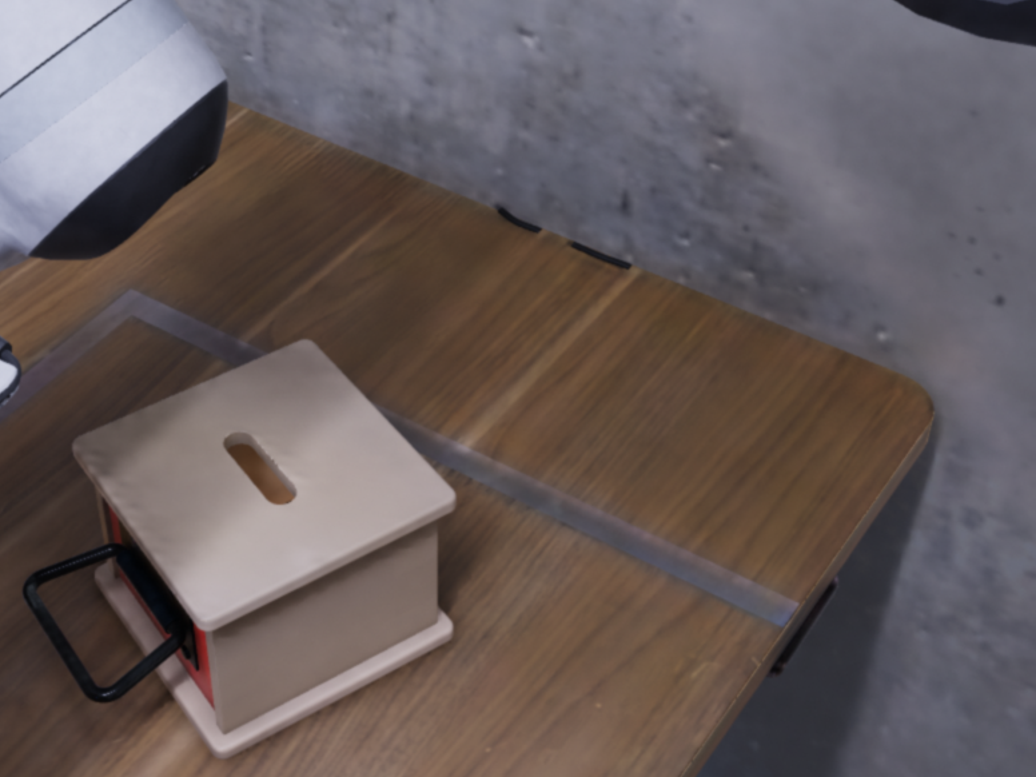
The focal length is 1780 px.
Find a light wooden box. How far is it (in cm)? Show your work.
Pixel: (307, 561)
Endpoints: (216, 376), (353, 691)
Size in the image = √((353 - 216)² + (691 - 376)²) = 344 px
True size ≈ 18.4 cm
Depth = focal length × true size / size in the image = 1780 × 18.4 / 344 = 95.2 cm
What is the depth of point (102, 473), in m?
0.93
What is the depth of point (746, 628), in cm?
97.0
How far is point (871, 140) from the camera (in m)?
1.06
